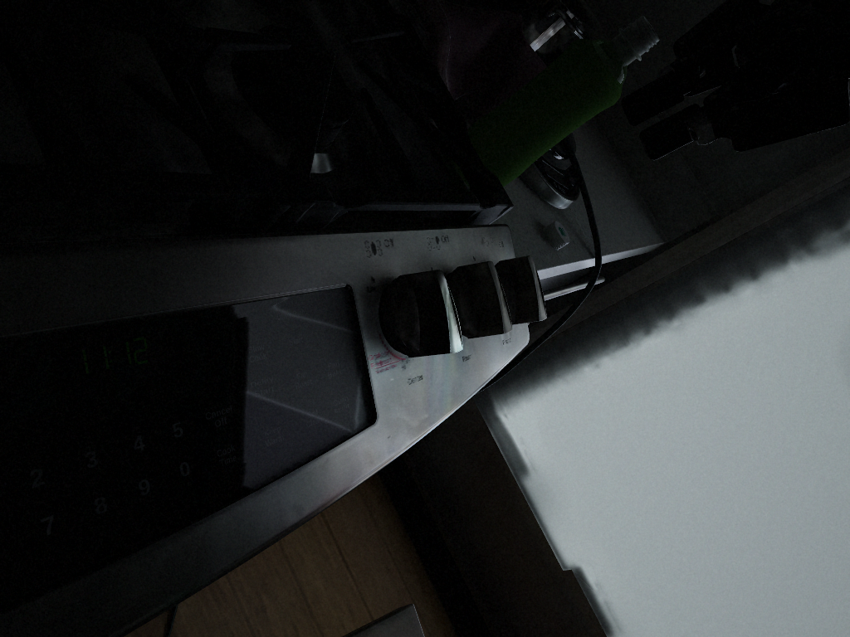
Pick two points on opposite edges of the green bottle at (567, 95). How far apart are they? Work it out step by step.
Physical size ≈ 6.0 cm
Edge pixels: (545, 68), (588, 120)
Apparent size = √((588 - 545)² + (120 - 68)²) = 67 px
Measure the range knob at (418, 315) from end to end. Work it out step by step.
Physical size ≈ 5.1 cm
Edge pixels: (412, 273), (424, 355)
Apparent size = √((424 - 412)² + (355 - 273)²) = 83 px
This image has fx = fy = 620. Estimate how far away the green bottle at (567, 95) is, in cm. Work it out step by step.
Depth = focal length × physical size / apparent size = 620 × 6.0 / 67 = 55.5 cm
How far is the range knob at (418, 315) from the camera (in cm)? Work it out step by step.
Depth = focal length × physical size / apparent size = 620 × 5.1 / 83 = 38.1 cm
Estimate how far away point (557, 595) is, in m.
1.421
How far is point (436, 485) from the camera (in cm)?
156.4
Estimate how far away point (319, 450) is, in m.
0.328
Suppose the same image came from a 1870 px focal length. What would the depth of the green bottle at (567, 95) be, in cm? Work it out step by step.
Depth = focal length × physical size / apparent size = 1870 × 6.0 / 67 = 167.5 cm
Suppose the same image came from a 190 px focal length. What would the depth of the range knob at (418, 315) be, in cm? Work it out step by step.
Depth = focal length × physical size / apparent size = 190 × 5.1 / 83 = 11.7 cm
